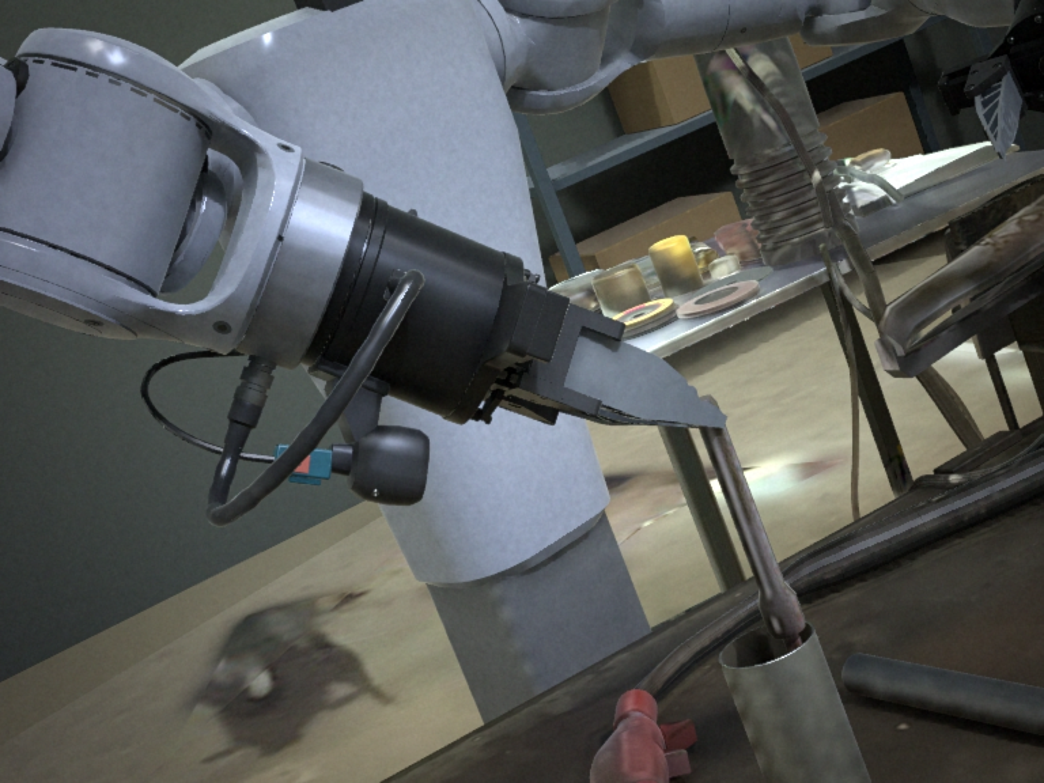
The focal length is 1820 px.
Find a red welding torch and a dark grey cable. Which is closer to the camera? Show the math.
Red welding torch: pixel (615, 763), depth ≈ 93.0 cm
Dark grey cable: pixel (978, 500), depth ≈ 113.5 cm
Compare the depths: 93.0 < 113.5
Closer: red welding torch
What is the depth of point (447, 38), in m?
1.277
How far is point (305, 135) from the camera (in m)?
1.203
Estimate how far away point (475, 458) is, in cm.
127.6
